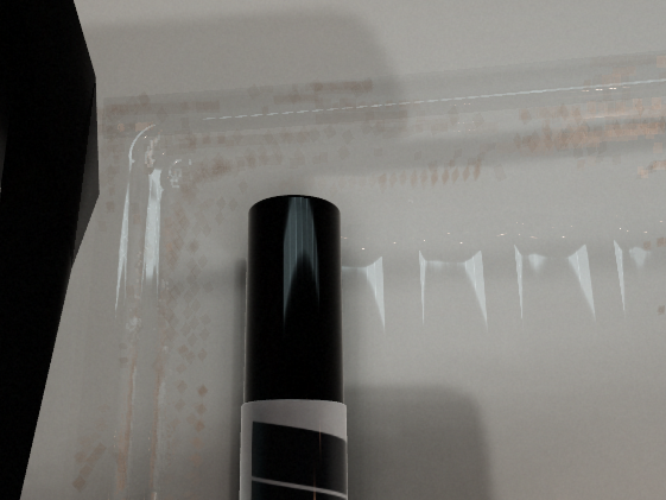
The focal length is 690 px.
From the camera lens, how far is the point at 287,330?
0.320 ft

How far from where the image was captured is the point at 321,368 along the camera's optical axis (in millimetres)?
97

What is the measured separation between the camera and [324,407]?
0.095 m

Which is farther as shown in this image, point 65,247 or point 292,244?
point 292,244

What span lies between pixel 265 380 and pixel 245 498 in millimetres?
16

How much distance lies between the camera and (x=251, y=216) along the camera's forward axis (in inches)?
4.23

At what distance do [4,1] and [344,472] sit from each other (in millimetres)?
87

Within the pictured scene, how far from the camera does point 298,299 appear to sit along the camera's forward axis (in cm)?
9.9

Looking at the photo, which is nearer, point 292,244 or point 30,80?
point 30,80

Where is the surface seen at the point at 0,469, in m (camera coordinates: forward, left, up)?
(0.019, 0.010, -0.006)

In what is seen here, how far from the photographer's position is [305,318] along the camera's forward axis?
98mm

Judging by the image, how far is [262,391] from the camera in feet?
0.314

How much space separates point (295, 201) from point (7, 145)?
8.4 centimetres

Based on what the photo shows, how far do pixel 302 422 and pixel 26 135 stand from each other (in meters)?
0.078

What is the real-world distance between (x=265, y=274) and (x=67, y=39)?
0.081 metres

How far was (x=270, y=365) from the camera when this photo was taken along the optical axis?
9.7cm

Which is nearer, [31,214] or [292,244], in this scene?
[31,214]

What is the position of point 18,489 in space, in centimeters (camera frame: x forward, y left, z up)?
(2.0, 0.9, -0.7)

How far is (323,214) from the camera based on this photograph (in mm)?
105

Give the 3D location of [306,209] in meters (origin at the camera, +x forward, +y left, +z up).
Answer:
(0.104, 0.004, 0.006)
